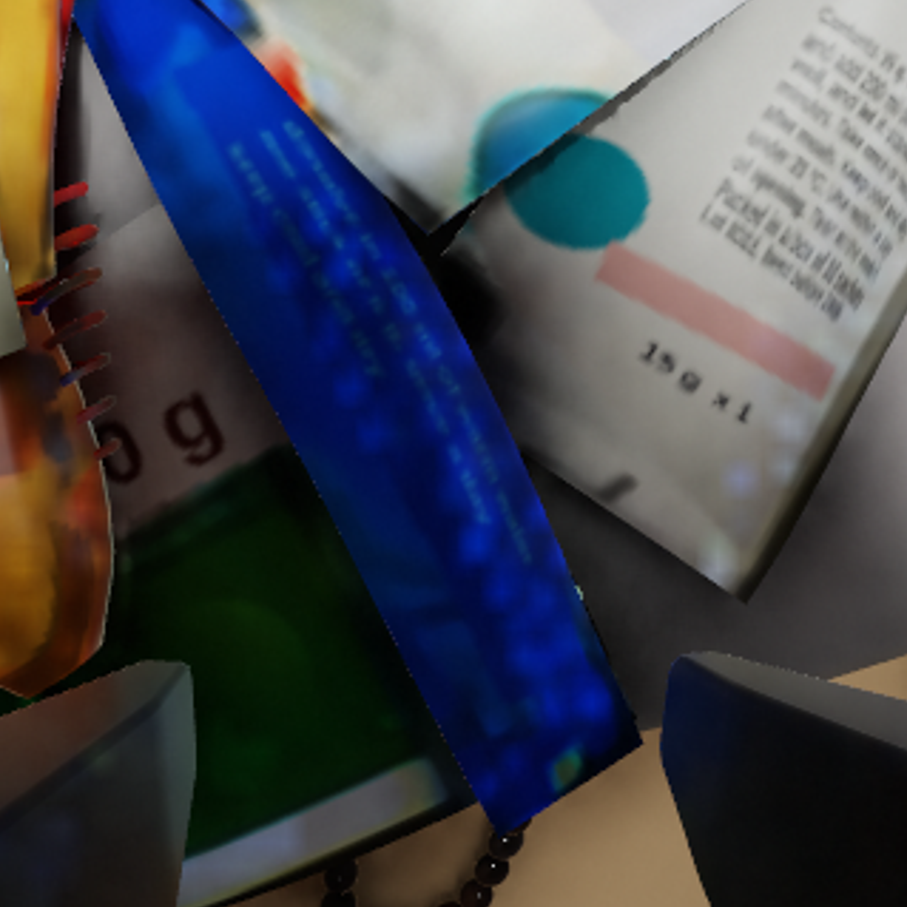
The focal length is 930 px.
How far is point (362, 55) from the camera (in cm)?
8.8
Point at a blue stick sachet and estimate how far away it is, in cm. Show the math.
Position in the image: (516, 598)
Edge pixels: (273, 407), (451, 312)
Size in pixels = √((451 - 273)² + (407 - 312)²) = 202 px
Actual size ≈ 2.0 cm
Depth = focal length × actual size / size in pixels = 930 × 2.0 / 202 = 9.2 cm
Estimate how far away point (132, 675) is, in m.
0.069
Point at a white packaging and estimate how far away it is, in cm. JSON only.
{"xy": [715, 268], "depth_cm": 8.9}
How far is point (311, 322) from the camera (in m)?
0.088
